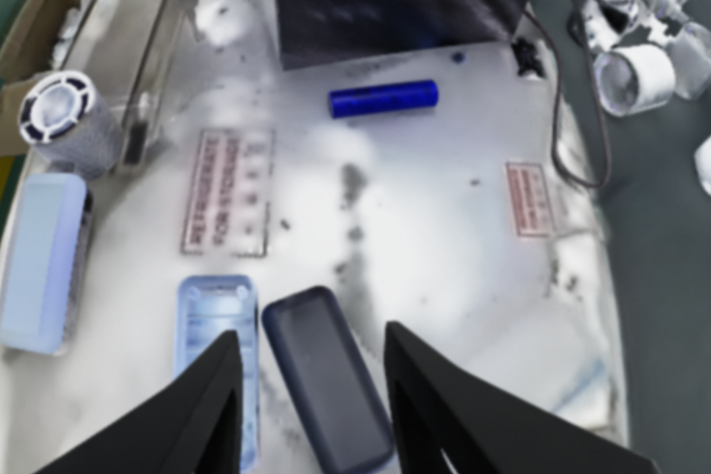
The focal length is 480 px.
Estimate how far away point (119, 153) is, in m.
0.292
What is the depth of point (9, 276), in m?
0.227
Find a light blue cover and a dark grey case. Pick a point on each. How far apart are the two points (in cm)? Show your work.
Light blue cover: at (48, 196), depth ~ 24.3 cm
Dark grey case: at (332, 424), depth ~ 21.5 cm
Gap across the image ~ 19.3 cm
Depth gap = 24.3 - 21.5 = 2.8 cm
Straight-line distance = sqrt(gap across the image**2 + depth gap**2) = sqrt(19.3**2 + 2.8**2) = 19.5 cm
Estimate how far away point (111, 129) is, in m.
0.277
